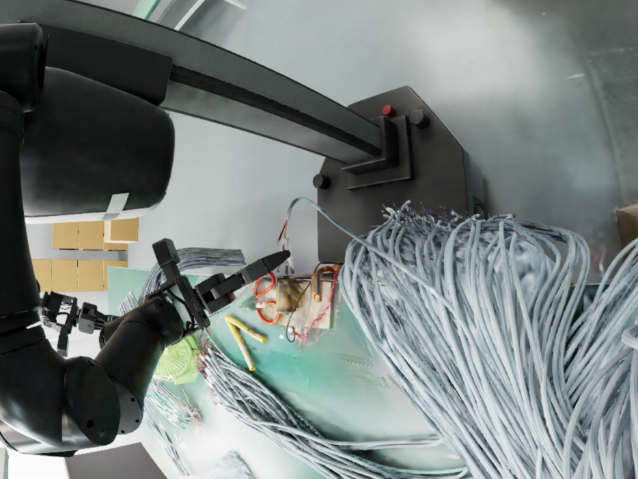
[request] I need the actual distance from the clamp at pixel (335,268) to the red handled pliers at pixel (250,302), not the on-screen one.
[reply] Going straight from the clamp at pixel (335,268) to the red handled pliers at pixel (250,302) covers 215 millimeters.
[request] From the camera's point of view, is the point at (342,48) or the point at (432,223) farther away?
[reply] Comparing how far the point at (432,223) and the point at (342,48) are from the camera, the farther is the point at (342,48).
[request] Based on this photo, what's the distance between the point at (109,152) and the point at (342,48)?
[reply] The estimated distance from the point at (342,48) to the point at (109,152) is 1605 millimeters.
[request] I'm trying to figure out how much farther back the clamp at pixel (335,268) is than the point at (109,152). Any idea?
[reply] The camera's distance to the clamp at pixel (335,268) is greater than its distance to the point at (109,152) by 235 millimeters.
